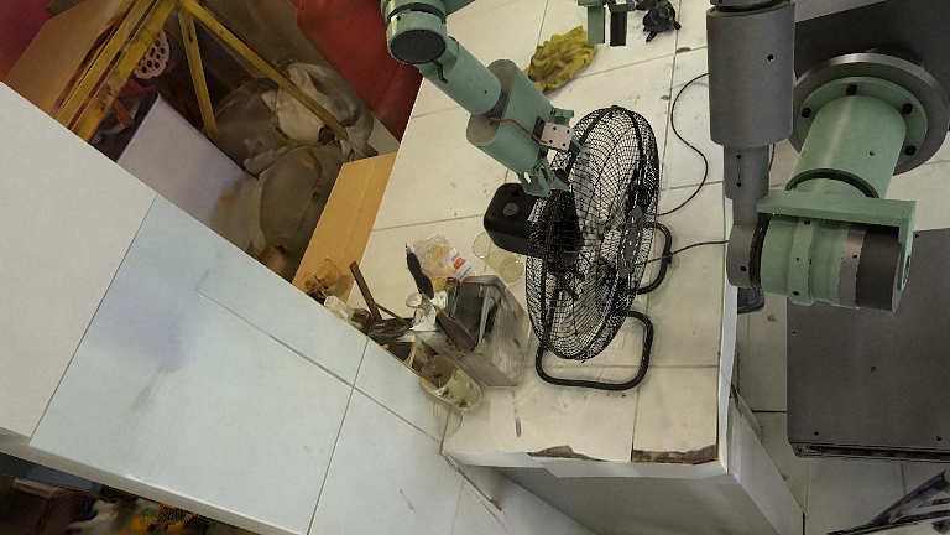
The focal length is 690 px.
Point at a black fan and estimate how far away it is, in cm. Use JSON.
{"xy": [512, 224], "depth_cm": 113.2}
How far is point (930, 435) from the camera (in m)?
1.432
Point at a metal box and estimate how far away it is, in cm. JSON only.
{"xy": [506, 356], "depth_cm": 132.5}
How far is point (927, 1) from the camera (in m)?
0.724
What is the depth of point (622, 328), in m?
1.325
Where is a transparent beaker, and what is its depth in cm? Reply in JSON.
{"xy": [444, 377], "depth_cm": 140.1}
